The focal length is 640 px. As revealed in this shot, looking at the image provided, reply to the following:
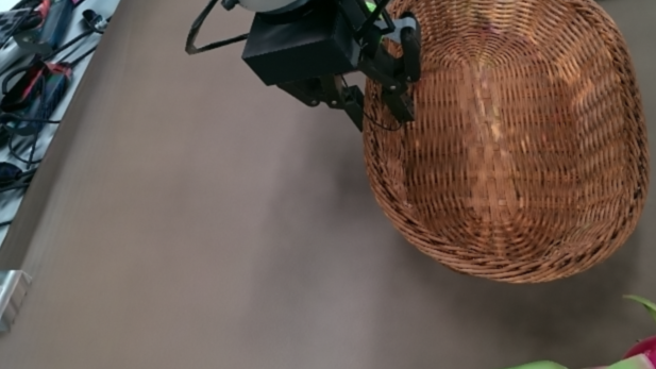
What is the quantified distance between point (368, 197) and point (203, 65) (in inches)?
11.44

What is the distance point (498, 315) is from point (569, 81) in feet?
0.82

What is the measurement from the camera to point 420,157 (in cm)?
62.7

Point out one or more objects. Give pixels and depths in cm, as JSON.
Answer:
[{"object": "brown wicker basket", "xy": [404, 164], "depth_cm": 62.2}]

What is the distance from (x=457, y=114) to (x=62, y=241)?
1.512 feet

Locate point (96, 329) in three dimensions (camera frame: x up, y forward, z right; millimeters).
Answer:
(-153, 675, -245)

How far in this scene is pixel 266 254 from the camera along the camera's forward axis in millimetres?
701

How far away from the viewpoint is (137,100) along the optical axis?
2.683 ft

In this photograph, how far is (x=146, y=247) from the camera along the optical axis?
2.351 feet

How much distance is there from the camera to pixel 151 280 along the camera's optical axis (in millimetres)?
697

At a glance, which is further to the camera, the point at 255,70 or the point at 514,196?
the point at 514,196

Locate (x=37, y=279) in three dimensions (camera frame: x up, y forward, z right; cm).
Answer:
(-10.5, 70.8, -32.2)

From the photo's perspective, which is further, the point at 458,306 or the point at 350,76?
the point at 350,76

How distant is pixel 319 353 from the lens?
2.113 feet

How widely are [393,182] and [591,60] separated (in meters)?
0.24

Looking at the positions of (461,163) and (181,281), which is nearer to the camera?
(461,163)

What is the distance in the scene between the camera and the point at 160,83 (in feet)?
2.72

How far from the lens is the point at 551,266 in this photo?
50.4 cm
